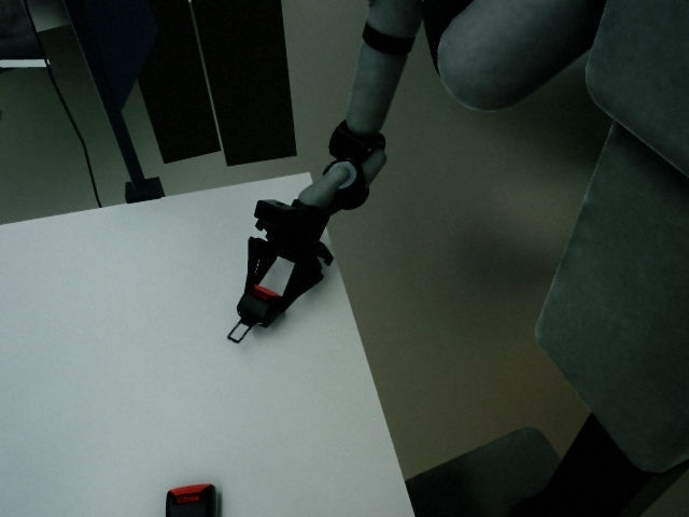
Along the viewing direction, how far away is the point at [674, 210] (centimetres)? Format: JSON -> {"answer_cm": 37.4}
Seen from the camera, which is farther off, the point at [349, 156] or the point at [528, 448]? Format: JSON -> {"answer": "point at [528, 448]"}
Based on this photo, what's the distance between the point at [528, 448] and the black buckle tongue clip at [266, 303] (centimetres)? Format: JSON -> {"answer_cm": 76.2}
What's the camera's distance to the black buckle tongue clip at [266, 303] (centimetres)? Format: JSON -> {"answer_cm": 76.9}
Tell me the distance from the viewpoint to the point at [336, 136]. Use centimetres. Format: JSON -> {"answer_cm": 82.0}
